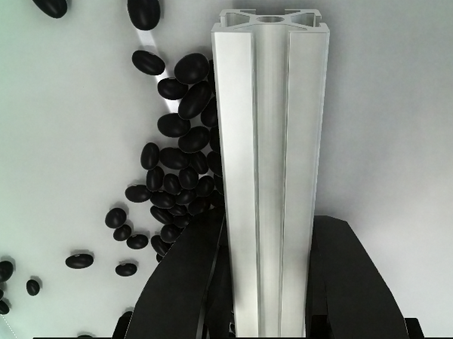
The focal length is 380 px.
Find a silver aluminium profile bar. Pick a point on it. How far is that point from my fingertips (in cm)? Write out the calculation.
Where the fingertips would meet: pixel (269, 243), depth ≈ 11.0 cm
Silver aluminium profile bar: pixel (261, 186), depth ≈ 8.7 cm
Forward = object depth − fingertip depth = 8.7 − 11.0 = -2.3 cm
Right of the fingertips ≈ -0.2 cm
Down from the fingertips ≈ -1.7 cm
Distance = √(forward² + right² + down²) = √((-2.3)² + (-0.2)² + (-1.7)²) = 2.9 cm
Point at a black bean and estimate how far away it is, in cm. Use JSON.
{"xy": [186, 193], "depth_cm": 10.8}
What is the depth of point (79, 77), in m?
0.092
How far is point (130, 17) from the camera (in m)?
0.081
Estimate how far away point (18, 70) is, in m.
0.092
